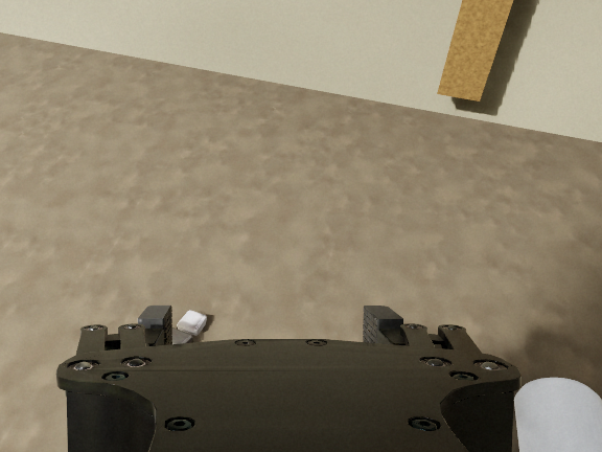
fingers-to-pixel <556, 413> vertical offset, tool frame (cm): down 5.8
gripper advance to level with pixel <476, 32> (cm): 31.7
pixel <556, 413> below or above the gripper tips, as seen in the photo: below
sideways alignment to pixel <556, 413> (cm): right 13.8
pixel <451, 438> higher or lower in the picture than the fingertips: lower
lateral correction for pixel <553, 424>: right
